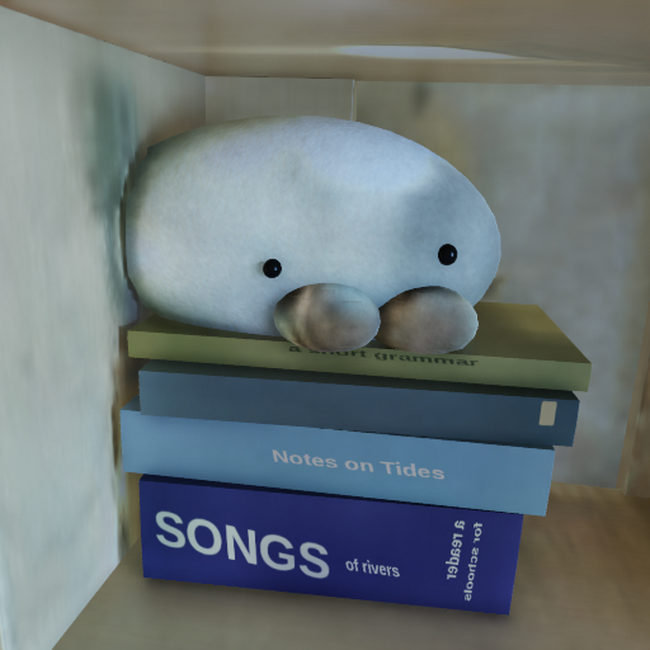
Q1. Is the white plush toy at 318,229 located more distant from the camera compared to pixel 505,26? Write 1 for yes and 0 for no.
A1. 1

Q2. Is the gap between the camera and pixel 243,301 smaller than 110 millimetres? Write 1 for yes and 0 for no.
A2. 0

Q3. Is pixel 222,243 farther from the camera than pixel 437,84, or is it the other way around?
A3. pixel 437,84

Q4. Does pixel 602,524 appear closer to the camera than pixel 489,648 in this picture? Write 1 for yes and 0 for no.
A4. 0

Q5. Compute the norm of the vector from the white plush toy at 318,229 to pixel 602,524.
A5. roughly 258 millimetres

Q6. How far away from the viewer does pixel 154,424 sit?
A6. roughly 288 millimetres

